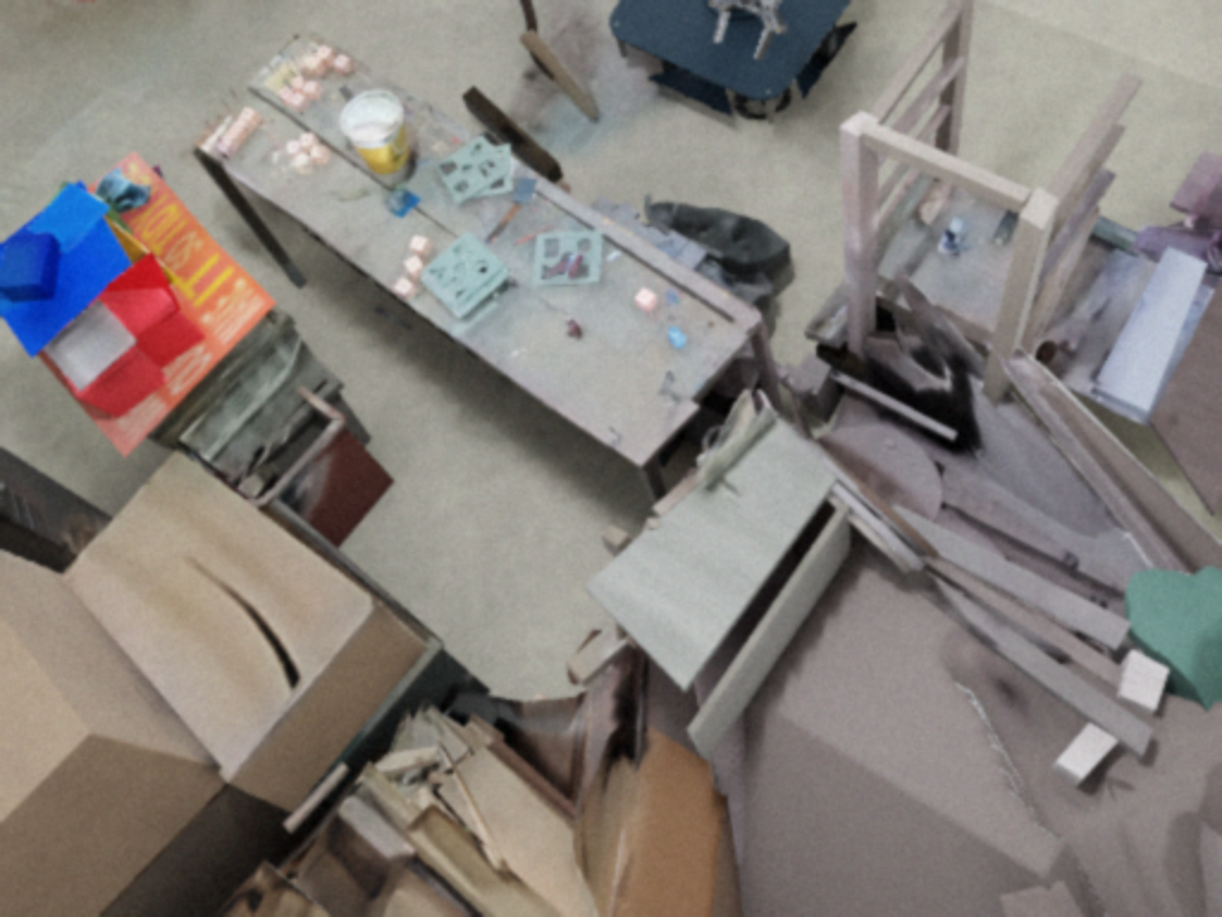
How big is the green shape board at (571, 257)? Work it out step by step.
Real size ≈ 13.6 cm
Edges: (534, 257), (600, 257)
Apparent size = 600 - 534 = 66 px
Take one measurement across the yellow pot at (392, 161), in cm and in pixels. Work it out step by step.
Real size ≈ 9.9 cm
Edges: (365, 160), (408, 140)
Apparent size = √((408 - 365)² + (160 - 140)²) = 47 px
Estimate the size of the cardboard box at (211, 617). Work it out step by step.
Real size ≈ 64.9 cm
Edges: (102, 528), (355, 735)
Apparent size = √((355 - 102)² + (735 - 528)²) = 327 px
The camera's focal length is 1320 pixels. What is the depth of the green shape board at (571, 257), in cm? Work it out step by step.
Distance = focal length × real size / apparent size = 1320 × 13.6 / 66 = 272.0 cm
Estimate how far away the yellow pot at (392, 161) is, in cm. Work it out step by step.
Distance = focal length × real size / apparent size = 1320 × 9.9 / 47 = 278.0 cm
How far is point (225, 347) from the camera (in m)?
2.58
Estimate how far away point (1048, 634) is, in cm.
235.1
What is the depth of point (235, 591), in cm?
250.7
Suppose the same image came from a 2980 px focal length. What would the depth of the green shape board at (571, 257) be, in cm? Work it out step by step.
Distance = focal length × real size / apparent size = 2980 × 13.6 / 66 = 614.1 cm
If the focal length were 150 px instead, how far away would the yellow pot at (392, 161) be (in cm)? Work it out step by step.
Distance = focal length × real size / apparent size = 150 × 9.9 / 47 = 31.6 cm
